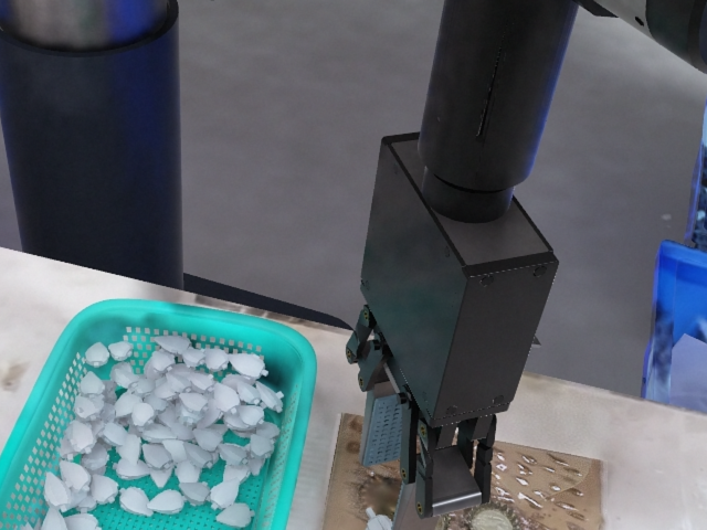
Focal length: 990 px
**Find the depth of the spot at pixel (441, 146).**
14.8 inches.

**What's the distance from my viewpoint to the spot at pixel (681, 380)?**
37.8 inches.

**How far would I have to move to get from the spot at pixel (473, 382) to the spot at pixel (441, 146) in a straight line?**
4.3 inches.

**the spot at pixel (99, 239) vs the spot at pixel (412, 446), which is further away**
The spot at pixel (99, 239).

**The spot at pixel (473, 382) vs the spot at pixel (368, 523), which is nearer the lens?**
The spot at pixel (473, 382).

**What's the camera depth reading for the spot at pixel (16, 529)?**
21.4 inches.

**Q: distance between the spot at pixel (681, 380) and the spot at pixel (16, 529)?**
25.7 inches.

